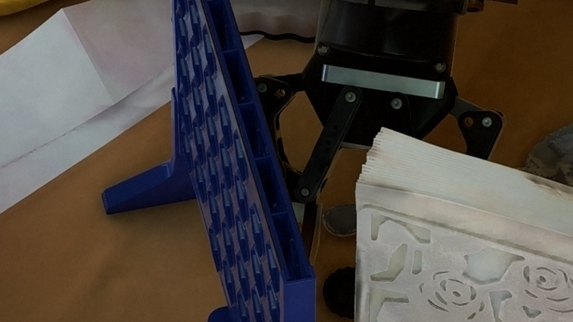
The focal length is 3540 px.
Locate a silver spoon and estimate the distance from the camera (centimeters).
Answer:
(571, 165), 198.1 centimeters

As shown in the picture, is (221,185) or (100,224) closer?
(221,185)

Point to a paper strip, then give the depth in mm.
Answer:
(20,182), 1976 mm

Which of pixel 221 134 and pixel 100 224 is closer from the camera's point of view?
pixel 221 134

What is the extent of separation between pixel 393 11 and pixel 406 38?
1.6 cm

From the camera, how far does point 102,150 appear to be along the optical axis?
6.540ft

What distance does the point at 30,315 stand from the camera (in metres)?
1.919

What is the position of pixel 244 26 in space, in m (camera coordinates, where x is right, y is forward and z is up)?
(-0.024, 2.040, 0.077)

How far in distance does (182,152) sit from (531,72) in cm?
22.5

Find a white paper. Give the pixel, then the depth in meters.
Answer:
(40, 89), 2.017 meters

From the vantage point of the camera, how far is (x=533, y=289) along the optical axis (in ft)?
5.830

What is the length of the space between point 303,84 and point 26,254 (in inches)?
7.27

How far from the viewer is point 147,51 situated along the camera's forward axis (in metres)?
2.036

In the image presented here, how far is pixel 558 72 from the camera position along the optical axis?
6.659ft

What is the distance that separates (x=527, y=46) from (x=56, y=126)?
276 mm

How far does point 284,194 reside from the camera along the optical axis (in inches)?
65.31

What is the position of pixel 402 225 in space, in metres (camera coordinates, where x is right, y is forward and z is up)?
(0.058, 1.779, -0.033)

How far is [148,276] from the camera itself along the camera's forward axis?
1.936m

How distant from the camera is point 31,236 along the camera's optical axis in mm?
1954

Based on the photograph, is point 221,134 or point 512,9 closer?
point 221,134
